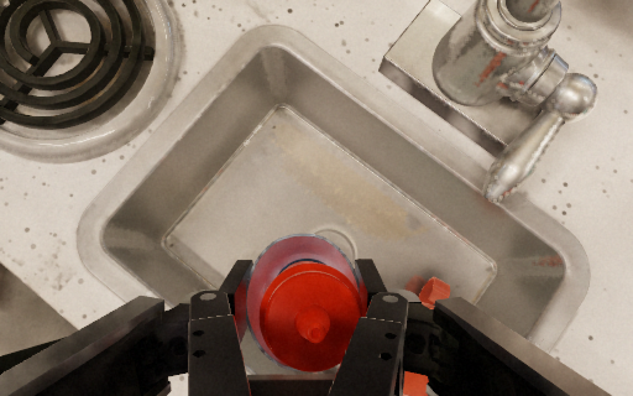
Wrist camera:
> The distance from the gripper fingertips to the surface at 309,118 is what?
A: 330mm
B: 163mm
C: 666mm
B: 163mm
> What horizontal-and-vertical displacement aligns the gripper with the tap lever at 514,166?
A: left by 105mm, up by 46mm
B: right by 105mm, down by 46mm
C: left by 105mm, down by 46mm
D: right by 105mm, up by 46mm
D: right by 105mm, up by 46mm
> Find: distance between gripper tips and the surface at 92,210.
A: 245mm
B: 137mm
B: 137mm
> What is the surface at 266,128's position relative to the fingertips, in the tool frame?
A: right by 33mm, down by 63mm, forward by 150mm
B: right by 33mm, up by 63mm, forward by 150mm
C: left by 33mm, down by 63mm, forward by 150mm
D: left by 33mm, up by 63mm, forward by 150mm
D: left by 33mm, up by 63mm, forward by 150mm
